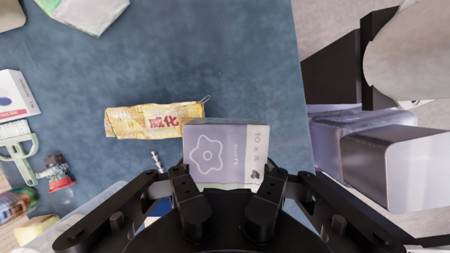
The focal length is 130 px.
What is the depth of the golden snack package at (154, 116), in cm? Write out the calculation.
Actual span ≈ 6.4 cm
Opposite edges: (154, 103), (155, 139)
Span in pixels = √((155 - 154)² + (139 - 103)²) = 36 px
Distance = focal length × actual span / span in pixels = 130 × 6.4 / 36 = 23.1 cm
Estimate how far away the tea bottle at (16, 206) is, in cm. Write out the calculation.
Actual span ≈ 6.5 cm
Opposite edges: (7, 190), (22, 216)
Span in pixels = √((22 - 7)² + (216 - 190)²) = 30 px
Distance = focal length × actual span / span in pixels = 130 × 6.5 / 30 = 28.2 cm
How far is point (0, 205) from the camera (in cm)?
26.0
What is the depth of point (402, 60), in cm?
19.4
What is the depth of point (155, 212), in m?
0.269
